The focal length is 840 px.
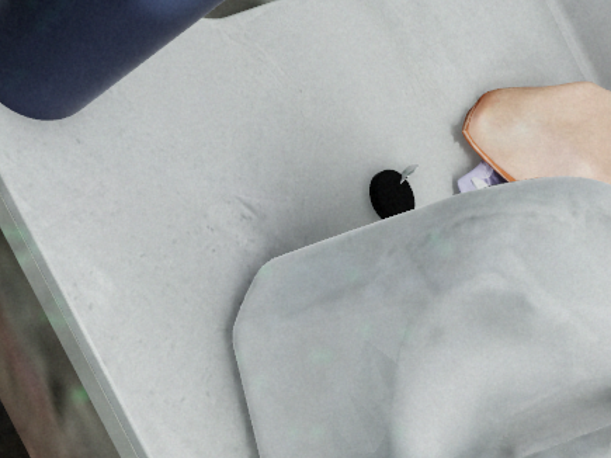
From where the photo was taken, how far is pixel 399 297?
0.378 meters

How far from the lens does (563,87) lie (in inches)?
27.71

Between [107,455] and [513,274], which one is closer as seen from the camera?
[513,274]

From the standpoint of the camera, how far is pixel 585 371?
354 mm

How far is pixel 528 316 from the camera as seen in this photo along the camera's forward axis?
1.135 feet

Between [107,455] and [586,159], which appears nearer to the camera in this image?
[107,455]

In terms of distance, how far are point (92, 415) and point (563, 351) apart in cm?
28.7

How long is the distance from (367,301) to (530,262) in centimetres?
7.9

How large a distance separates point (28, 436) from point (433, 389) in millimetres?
325

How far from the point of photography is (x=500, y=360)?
14.18 inches

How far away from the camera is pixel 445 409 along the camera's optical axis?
0.381m

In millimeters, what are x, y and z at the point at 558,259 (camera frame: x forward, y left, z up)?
(348, -102, -12)

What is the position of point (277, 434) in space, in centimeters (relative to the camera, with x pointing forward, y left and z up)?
(44.9, 1.5, -10.6)

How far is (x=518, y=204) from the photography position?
1.210 feet

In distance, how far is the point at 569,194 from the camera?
1.230 feet

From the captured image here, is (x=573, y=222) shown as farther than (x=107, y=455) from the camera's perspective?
No

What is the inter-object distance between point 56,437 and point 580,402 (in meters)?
0.339
